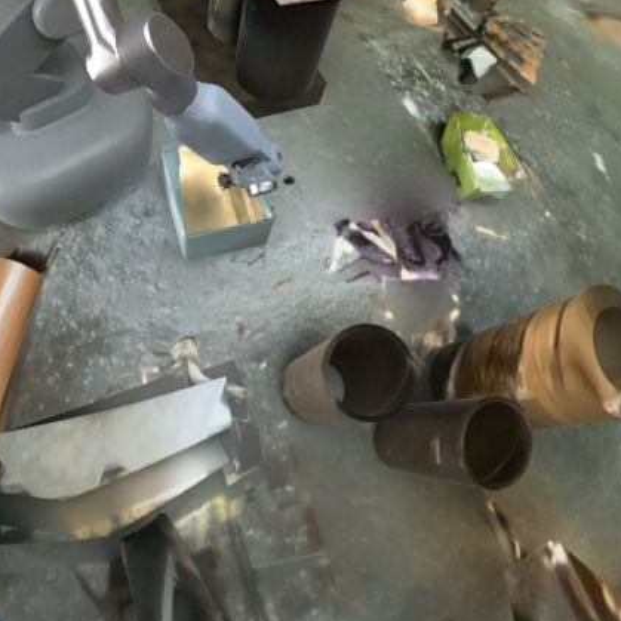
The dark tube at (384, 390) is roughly 17.0 cm across.
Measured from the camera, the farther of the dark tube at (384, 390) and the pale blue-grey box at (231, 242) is the pale blue-grey box.
